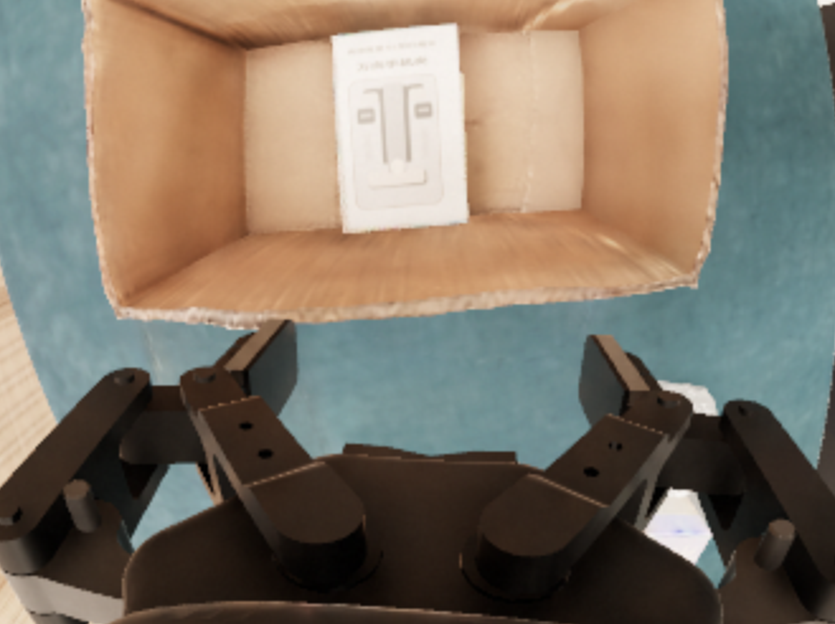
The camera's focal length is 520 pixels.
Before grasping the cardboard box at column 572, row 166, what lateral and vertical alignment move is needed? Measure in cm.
right: 7.8, up: 4.3
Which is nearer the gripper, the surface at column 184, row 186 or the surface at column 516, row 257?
surface at column 516, row 257
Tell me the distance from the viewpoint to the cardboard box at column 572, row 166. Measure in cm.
31.9
